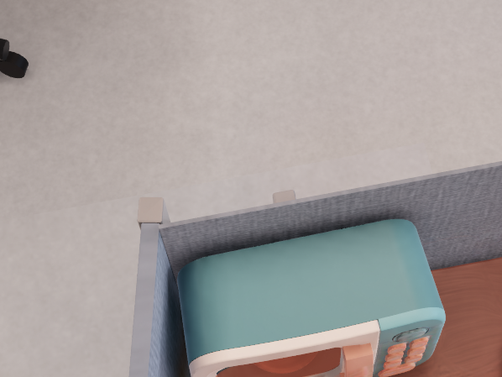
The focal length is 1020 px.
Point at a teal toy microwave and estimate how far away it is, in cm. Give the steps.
Pixel: (316, 287)
Edge pixels: (185, 341), (437, 289)
Size in the image = √((437 - 185)² + (341 - 289)²) = 257 px
True size ≈ 22.5 cm
Distance = focal length · true size / size in the image = 1020 · 22.5 / 257 = 89.3 cm
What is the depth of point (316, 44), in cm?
200.0
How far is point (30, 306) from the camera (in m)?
1.829
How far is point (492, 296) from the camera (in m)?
1.045
